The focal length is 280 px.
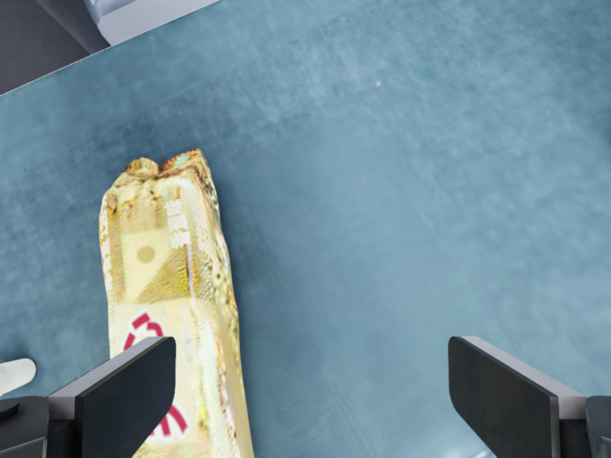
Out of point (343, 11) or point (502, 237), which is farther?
point (343, 11)

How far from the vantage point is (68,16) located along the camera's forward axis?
0.31 meters

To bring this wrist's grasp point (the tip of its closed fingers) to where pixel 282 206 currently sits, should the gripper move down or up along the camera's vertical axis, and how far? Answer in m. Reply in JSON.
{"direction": "up", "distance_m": 0.060}

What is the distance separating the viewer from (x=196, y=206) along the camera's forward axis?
0.523 ft

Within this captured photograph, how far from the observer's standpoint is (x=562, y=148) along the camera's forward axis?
20.4 centimetres

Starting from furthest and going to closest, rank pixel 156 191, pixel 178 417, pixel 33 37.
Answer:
pixel 33 37
pixel 156 191
pixel 178 417

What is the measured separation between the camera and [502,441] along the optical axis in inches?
2.55

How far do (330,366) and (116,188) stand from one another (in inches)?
6.74

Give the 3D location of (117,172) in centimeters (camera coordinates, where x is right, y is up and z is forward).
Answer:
(-14.0, 4.3, 21.3)

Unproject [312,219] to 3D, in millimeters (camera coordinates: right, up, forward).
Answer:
(5, 7, 202)

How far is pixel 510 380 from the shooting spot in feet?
0.20

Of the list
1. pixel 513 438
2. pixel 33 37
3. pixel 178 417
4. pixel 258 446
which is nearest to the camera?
pixel 513 438

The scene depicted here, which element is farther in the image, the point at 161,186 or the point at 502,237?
the point at 502,237

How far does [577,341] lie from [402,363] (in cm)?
11.4

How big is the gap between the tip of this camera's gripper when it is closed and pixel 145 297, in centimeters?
10.2

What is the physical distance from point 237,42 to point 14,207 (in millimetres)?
211

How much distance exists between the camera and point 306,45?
0.22m

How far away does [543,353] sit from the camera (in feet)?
0.60

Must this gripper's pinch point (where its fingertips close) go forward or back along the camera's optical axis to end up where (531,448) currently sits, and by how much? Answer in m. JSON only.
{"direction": "back", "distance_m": 0.038}

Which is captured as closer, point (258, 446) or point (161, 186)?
point (161, 186)

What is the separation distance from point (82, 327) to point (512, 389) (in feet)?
0.80

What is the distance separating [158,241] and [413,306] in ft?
0.53

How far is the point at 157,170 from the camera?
0.18m

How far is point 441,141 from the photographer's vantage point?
208mm

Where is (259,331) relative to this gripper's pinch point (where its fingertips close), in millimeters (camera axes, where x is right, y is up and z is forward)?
(-33, -26, 97)

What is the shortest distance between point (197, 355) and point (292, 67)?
0.686 ft

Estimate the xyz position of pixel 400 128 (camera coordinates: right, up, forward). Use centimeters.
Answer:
(7.0, 7.4, 21.0)
